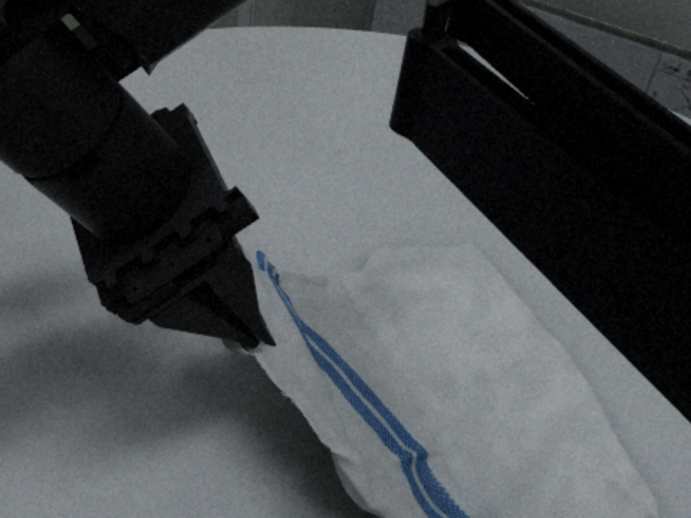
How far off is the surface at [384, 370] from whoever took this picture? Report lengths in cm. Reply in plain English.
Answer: I'd estimate 47.6 cm.
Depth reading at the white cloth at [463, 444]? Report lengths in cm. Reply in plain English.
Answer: Roughly 45.0 cm from the viewpoint.
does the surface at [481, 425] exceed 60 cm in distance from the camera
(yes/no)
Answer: no
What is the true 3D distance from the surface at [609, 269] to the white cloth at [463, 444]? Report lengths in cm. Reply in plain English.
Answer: Close to 19.4 cm.
